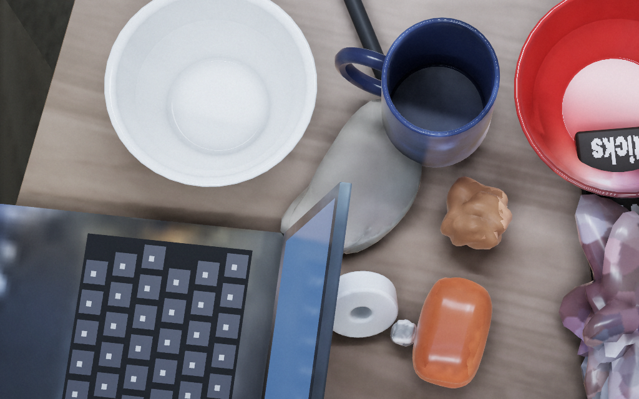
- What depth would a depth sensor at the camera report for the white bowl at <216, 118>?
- The depth is 1.37 metres.
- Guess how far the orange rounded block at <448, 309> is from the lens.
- 1.29 metres.
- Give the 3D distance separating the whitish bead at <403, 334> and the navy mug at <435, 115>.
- Best guess: 0.16 metres.
